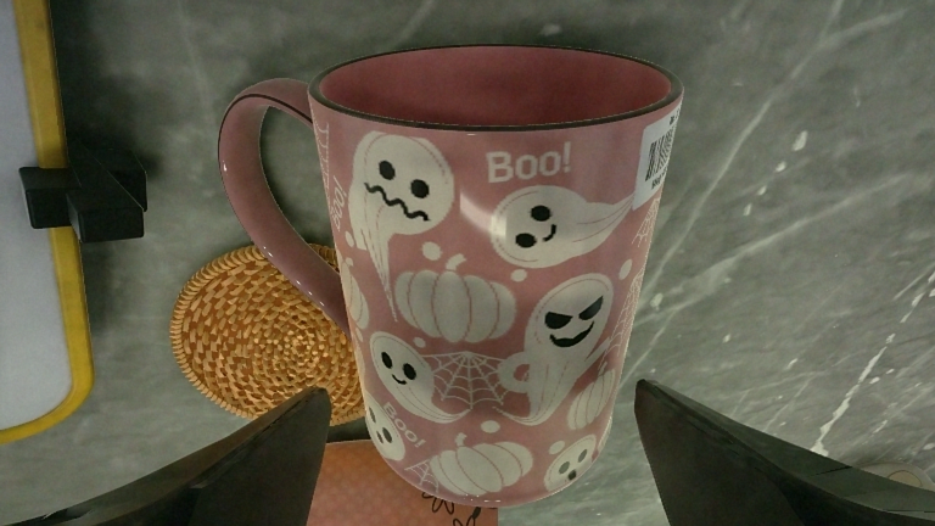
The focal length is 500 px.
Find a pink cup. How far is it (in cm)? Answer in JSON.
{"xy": [496, 297], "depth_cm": 10.4}
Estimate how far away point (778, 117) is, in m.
0.184
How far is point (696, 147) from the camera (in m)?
0.186
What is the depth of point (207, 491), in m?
0.084
